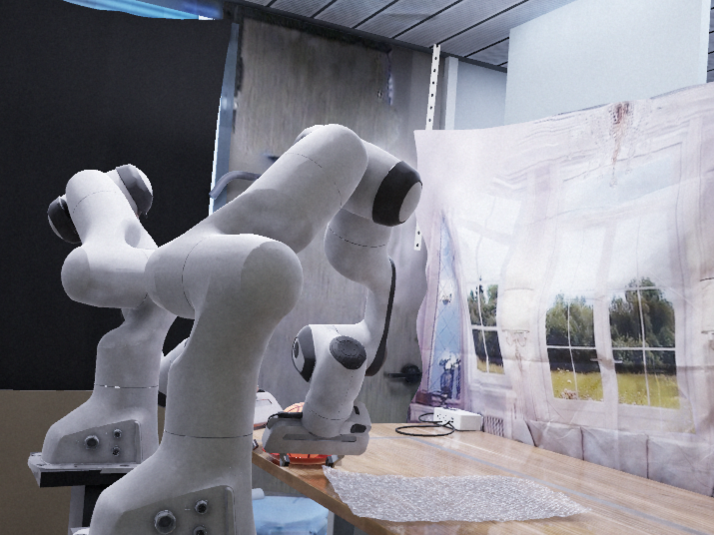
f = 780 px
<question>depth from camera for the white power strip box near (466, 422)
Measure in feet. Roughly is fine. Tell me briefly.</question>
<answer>Roughly 7 feet.</answer>
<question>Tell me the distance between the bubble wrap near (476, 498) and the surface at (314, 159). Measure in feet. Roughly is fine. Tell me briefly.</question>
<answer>I get 2 feet.</answer>
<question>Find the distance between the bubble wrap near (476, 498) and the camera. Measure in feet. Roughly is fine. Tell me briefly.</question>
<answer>About 5 feet from the camera.</answer>
